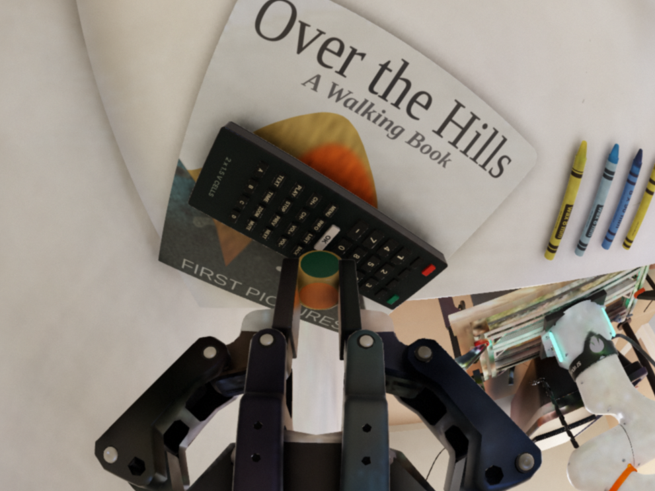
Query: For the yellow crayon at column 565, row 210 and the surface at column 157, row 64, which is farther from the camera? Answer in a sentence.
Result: The yellow crayon at column 565, row 210, it's more distant.
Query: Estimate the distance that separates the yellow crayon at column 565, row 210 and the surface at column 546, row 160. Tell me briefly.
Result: 39 mm or so.
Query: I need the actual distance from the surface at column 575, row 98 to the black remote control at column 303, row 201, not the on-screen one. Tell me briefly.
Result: 162 mm
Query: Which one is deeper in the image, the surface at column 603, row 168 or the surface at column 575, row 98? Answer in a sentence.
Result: That's the surface at column 603, row 168.
